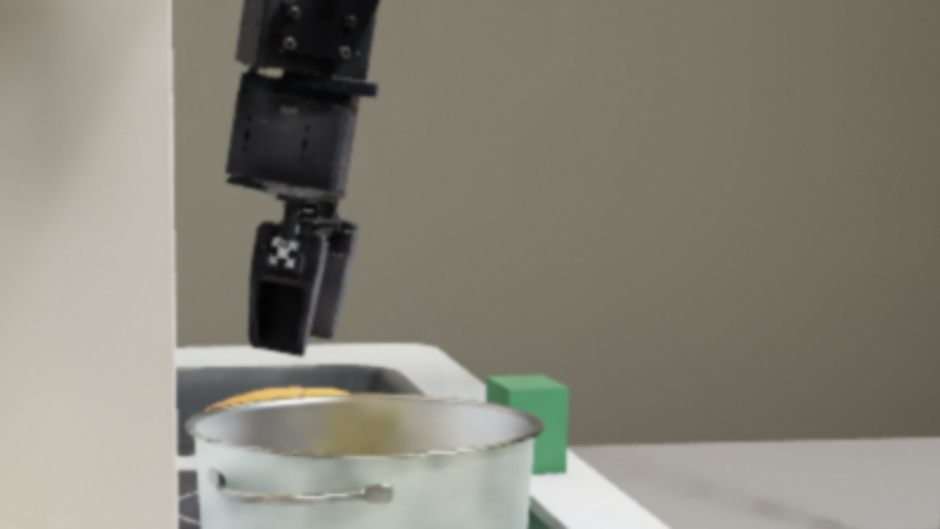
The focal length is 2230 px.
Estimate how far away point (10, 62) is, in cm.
62.9
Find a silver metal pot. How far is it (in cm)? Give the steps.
Pixel: (381, 509)
Edge pixels: (200, 500), (528, 500)
Span in pixels = 528 − 200 = 328 px
Real span ≈ 10.8 cm
Depth = focal length × real span ÷ span in pixels = 2230 × 10.8 ÷ 328 = 73.4 cm
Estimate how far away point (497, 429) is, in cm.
78.5
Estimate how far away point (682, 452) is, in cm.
163.5
